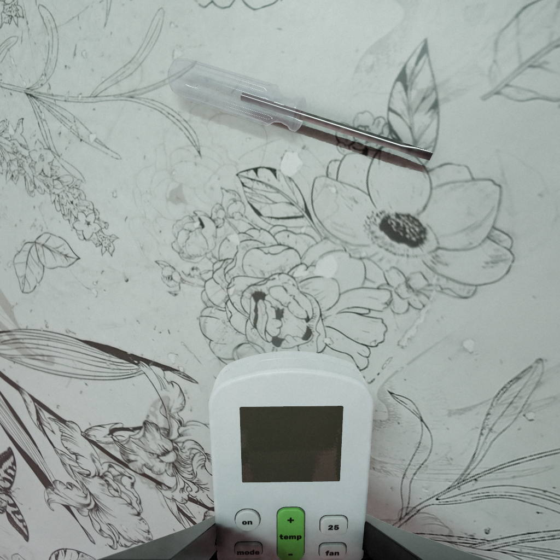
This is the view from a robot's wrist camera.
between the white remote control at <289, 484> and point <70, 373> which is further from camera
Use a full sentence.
Depth comparison of the white remote control at <289, 484> and point <70, 373>: the farther is point <70, 373>.
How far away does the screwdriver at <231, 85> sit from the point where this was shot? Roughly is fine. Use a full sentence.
In camera coordinates, the screwdriver at <231, 85> has a depth of 16 cm.
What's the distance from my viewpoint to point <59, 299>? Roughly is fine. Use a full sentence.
The depth of point <59, 299> is 24 cm.
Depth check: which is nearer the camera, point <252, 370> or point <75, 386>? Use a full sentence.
Checking point <252, 370> against point <75, 386>, the one with less depth is point <252, 370>.
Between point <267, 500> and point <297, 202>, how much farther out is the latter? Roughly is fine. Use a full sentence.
How much farther point <297, 202> is than point <267, 500> from the camera: 6 cm.
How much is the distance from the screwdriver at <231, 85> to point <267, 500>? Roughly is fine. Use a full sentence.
The straight-line distance between the screwdriver at <231, 85> and point <267, 500> is 18 cm.
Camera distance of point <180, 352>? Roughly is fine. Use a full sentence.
Looking through the camera, point <180, 352> is about 22 cm away.
